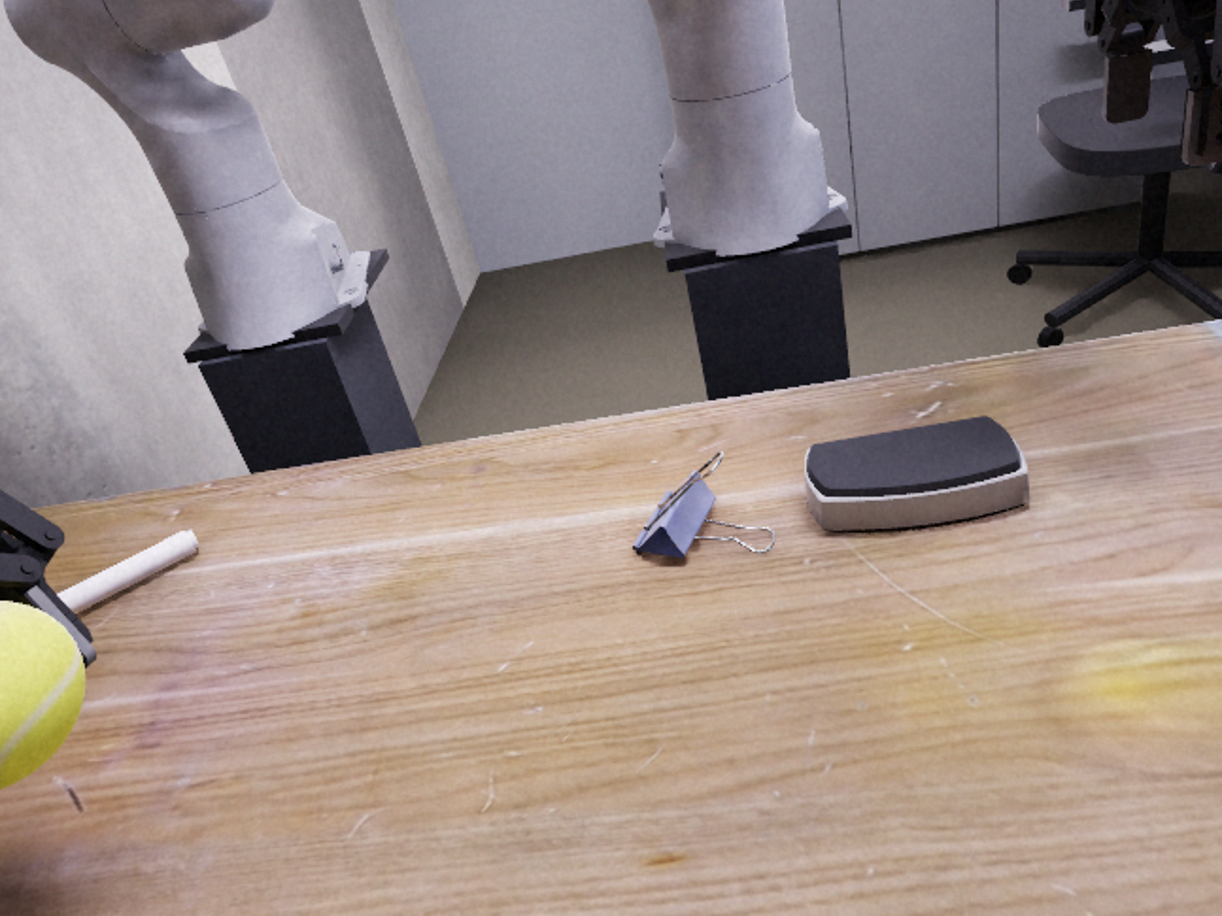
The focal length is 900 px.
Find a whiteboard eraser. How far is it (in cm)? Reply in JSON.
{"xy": [983, 476], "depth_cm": 46.1}
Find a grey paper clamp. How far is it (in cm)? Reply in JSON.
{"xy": [665, 537], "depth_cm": 50.7}
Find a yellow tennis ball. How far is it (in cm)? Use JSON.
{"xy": [27, 694], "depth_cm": 30.4}
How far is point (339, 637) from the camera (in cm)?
50.4
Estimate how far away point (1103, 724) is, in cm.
35.6
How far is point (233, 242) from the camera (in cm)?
86.2
